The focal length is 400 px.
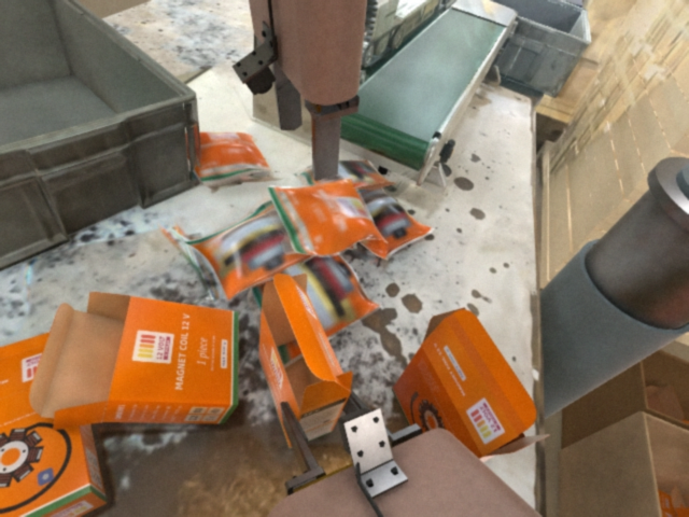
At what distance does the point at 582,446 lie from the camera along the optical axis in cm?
113.9

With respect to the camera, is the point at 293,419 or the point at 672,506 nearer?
the point at 293,419

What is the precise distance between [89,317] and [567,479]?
1299 mm

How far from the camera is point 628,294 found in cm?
54.0

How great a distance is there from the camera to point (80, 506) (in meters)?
0.317

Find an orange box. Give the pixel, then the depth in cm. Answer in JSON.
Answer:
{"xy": [85, 355], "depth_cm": 37.1}

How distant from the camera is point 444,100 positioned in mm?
629

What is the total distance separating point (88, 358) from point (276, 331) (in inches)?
6.84

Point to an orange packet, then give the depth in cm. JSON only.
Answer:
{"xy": [319, 232], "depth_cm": 50.3}

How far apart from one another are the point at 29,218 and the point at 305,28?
1.324ft

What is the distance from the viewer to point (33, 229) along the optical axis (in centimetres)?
47.4

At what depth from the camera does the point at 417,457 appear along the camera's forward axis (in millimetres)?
268

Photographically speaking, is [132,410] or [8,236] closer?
[132,410]

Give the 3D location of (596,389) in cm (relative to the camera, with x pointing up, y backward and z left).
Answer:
(-39.4, -120.5, -76.1)

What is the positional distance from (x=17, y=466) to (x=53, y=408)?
44mm

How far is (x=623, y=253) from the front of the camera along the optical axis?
1.757ft

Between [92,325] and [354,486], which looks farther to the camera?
[92,325]

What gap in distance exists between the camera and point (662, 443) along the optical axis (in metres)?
1.021

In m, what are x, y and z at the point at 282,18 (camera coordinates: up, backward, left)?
(0.174, -0.290, 0.045)
